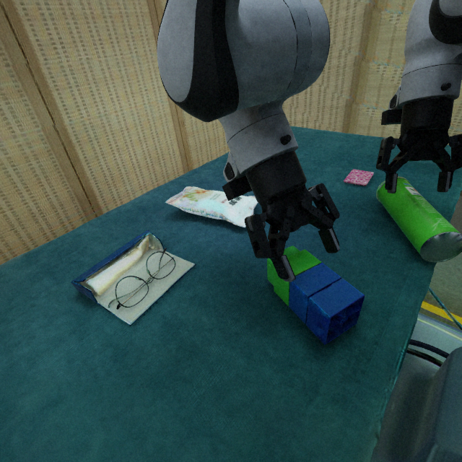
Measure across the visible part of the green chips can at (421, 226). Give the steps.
Physical size ≈ 20.3 cm
Opposite edges: (381, 187), (453, 257)
Apparent size = √((453 - 381)² + (257 - 187)²) = 100 px
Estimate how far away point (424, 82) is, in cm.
44.6
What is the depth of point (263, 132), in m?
0.332
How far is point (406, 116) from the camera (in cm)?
48.5
